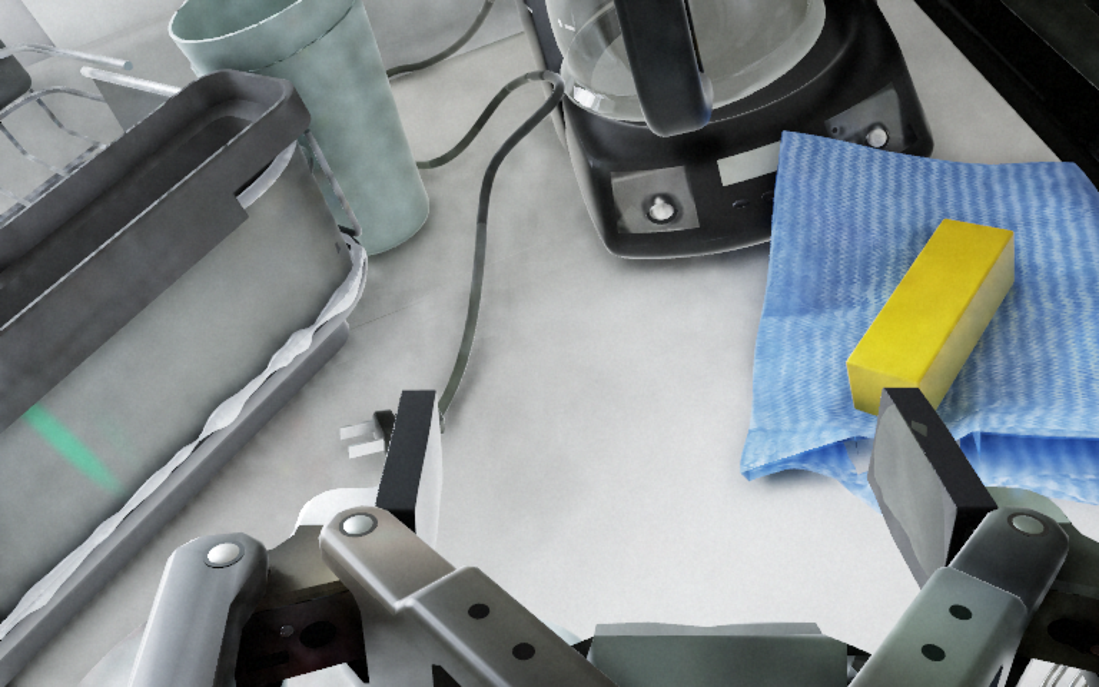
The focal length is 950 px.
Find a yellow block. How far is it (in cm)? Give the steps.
Position in the image: (952, 264)
Opposite edges: (873, 414), (988, 226)
Size in pixels = √((988 - 873)² + (414 - 226)²) = 220 px
Real size ≈ 8.6 cm
Distance from the camera = focal length × real size / size in pixels = 950 × 8.6 / 220 = 37.1 cm
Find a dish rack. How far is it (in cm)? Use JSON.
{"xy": [175, 178], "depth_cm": 41.7}
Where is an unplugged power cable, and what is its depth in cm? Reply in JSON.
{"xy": [537, 76], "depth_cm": 49.7}
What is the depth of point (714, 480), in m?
0.356
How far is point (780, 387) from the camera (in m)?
0.373
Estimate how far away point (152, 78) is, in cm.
66.9
